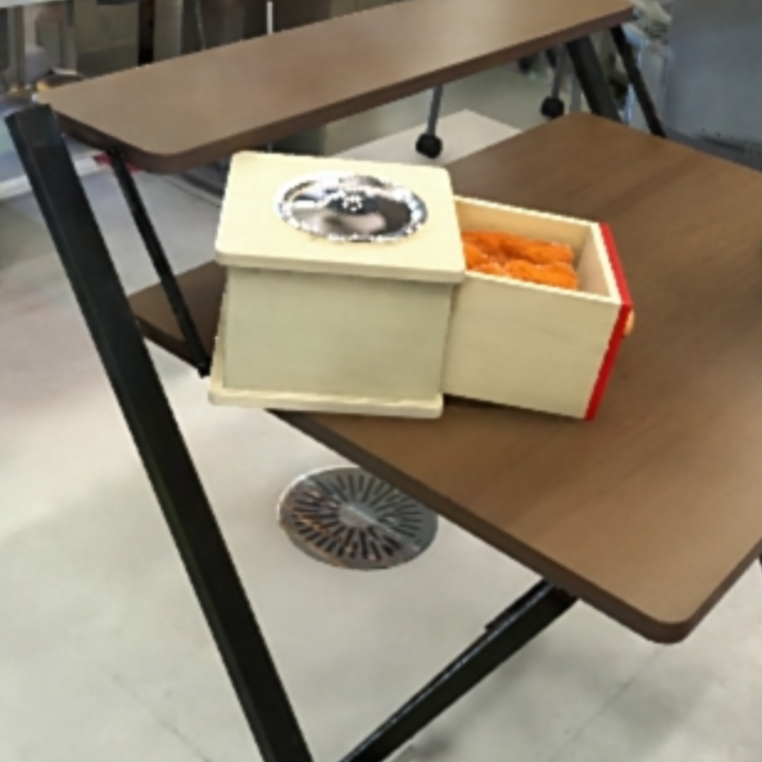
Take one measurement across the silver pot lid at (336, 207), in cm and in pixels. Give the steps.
Real size ~ 9.7 cm
Edges: (275, 207), (424, 207)
Size in pixels = 424 - 275 = 149 px
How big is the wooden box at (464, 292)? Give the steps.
Real size ~ 24.6 cm
Edges: (227, 278), (630, 303)
Size in pixels = sqrt((630 - 227)**2 + (303 - 278)**2) = 404 px
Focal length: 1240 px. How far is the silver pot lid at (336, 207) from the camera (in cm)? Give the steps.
Distance = focal length * real size / size in pixels = 1240 * 9.7 / 149 = 80.7 cm
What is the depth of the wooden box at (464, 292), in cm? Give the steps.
Distance = focal length * real size / size in pixels = 1240 * 24.6 / 404 = 75.5 cm
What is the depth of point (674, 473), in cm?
75.7
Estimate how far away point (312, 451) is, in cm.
190.6
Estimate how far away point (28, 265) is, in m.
2.33
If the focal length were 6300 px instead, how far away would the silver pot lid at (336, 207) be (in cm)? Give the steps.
Distance = focal length * real size / size in pixels = 6300 * 9.7 / 149 = 410.1 cm
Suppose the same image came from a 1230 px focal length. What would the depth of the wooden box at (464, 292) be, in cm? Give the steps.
Distance = focal length * real size / size in pixels = 1230 * 24.6 / 404 = 74.9 cm
